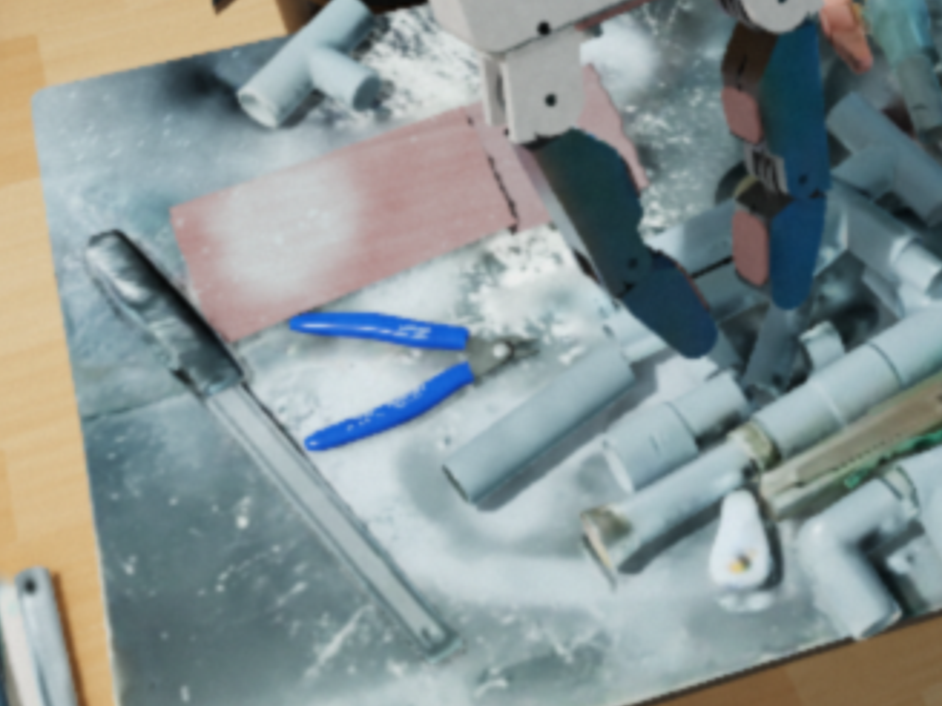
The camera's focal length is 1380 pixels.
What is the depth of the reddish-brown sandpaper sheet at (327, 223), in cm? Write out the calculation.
Physical size: about 16.4 cm
Edges: (193, 278), (487, 160)
Apparent size = sqrt((487 - 193)^2 + (278 - 160)^2) = 317 px
Depth = focal length * physical size / apparent size = 1380 * 16.4 / 317 = 71.4 cm
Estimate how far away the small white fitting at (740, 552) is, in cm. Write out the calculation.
Physical size: about 4.6 cm
Edges: (740, 491), (740, 590)
Apparent size = 590 - 491 = 99 px
Depth = focal length * physical size / apparent size = 1380 * 4.6 / 99 = 64.1 cm
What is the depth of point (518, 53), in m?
0.523
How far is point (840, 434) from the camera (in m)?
0.651
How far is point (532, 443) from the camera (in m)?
0.645
